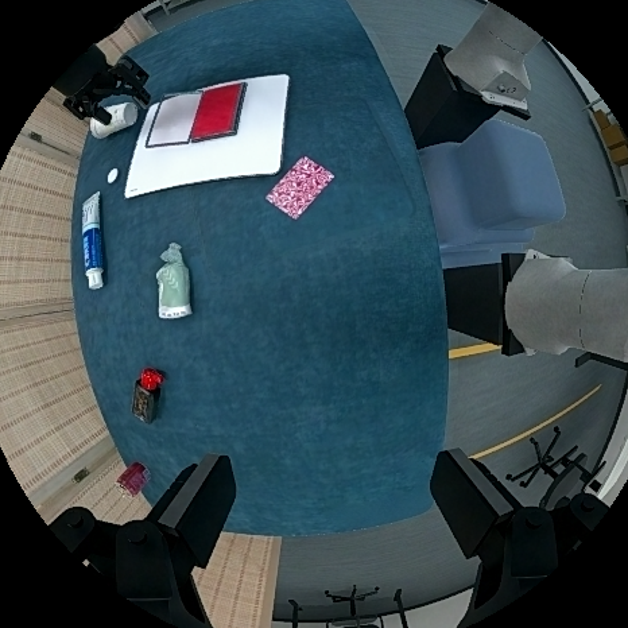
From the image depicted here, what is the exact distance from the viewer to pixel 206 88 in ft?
0.889

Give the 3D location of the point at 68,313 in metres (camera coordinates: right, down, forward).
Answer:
(-0.826, 0.005, 0.508)

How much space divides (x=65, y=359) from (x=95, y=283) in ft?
1.280

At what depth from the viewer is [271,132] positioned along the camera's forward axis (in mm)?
285

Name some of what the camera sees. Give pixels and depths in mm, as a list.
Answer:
- pink card (310, 183): 299 mm
- flat case (225, 107): 270 mm
- green small packet (171, 305): 297 mm
- red soda can (127, 484): 293 mm
- whiteboard (251, 140): 287 mm
- black bottle (144, 410): 315 mm

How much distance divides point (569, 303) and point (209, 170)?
20.84 inches

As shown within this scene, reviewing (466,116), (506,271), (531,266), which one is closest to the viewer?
(531,266)

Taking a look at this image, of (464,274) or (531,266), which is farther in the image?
(464,274)

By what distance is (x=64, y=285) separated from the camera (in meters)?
0.478

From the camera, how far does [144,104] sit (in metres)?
0.195

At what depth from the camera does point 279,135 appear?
28.5 cm

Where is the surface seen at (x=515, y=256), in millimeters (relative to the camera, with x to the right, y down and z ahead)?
(324, -91, 285)

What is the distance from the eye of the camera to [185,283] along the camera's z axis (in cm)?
30.5

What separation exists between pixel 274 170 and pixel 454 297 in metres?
0.435

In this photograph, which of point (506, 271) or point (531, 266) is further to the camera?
point (506, 271)

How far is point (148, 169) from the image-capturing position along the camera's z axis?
292mm

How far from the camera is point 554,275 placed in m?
0.213

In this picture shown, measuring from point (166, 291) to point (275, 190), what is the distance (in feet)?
0.691
